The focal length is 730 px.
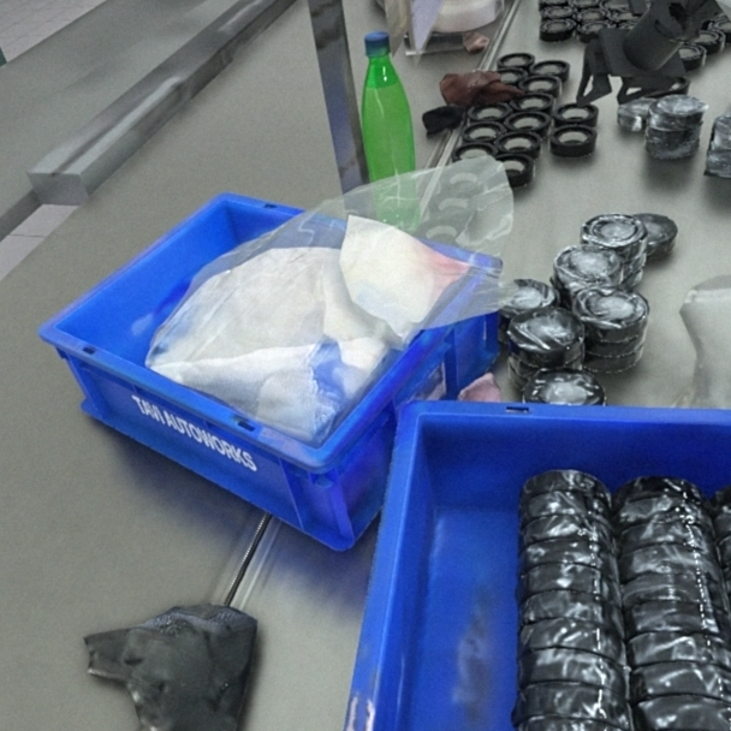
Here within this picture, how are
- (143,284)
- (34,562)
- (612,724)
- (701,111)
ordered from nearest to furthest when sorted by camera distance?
(612,724) → (34,562) → (143,284) → (701,111)

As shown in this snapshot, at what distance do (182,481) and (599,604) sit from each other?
431 mm

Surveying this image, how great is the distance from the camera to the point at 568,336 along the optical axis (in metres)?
0.751

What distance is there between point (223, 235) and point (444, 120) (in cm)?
51.8

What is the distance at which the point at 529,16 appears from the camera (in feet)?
5.359

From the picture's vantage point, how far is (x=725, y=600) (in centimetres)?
53.2

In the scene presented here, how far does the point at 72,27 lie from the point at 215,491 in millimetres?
1945

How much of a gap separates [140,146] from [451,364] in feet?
3.265

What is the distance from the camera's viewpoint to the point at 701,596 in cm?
52.0

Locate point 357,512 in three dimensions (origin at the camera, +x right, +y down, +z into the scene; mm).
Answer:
(-8, 139, 685)

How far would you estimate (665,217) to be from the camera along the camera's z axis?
3.135 feet

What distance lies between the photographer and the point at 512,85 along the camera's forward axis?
133.8cm

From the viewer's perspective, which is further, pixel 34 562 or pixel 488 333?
pixel 488 333

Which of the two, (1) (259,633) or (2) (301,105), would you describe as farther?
(2) (301,105)

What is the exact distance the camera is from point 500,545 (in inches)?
25.60

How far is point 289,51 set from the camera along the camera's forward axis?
1700mm

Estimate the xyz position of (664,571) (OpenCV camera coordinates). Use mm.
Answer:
(215, 149, 538)
